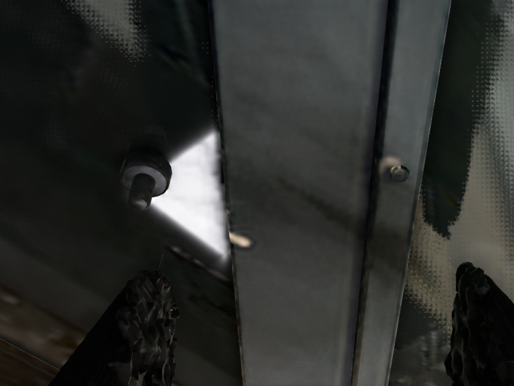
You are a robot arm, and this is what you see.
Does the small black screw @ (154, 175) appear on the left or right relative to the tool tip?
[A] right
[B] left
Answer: B
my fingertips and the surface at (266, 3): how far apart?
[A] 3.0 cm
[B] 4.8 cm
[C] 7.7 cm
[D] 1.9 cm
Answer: B
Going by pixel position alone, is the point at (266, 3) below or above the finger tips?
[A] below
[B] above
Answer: B
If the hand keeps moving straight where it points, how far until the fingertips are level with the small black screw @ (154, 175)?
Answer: 0.7 cm
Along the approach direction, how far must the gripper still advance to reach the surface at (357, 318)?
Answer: 0.6 cm
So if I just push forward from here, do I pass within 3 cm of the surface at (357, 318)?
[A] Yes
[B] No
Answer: A
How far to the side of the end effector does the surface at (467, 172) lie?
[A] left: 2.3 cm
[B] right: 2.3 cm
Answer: B
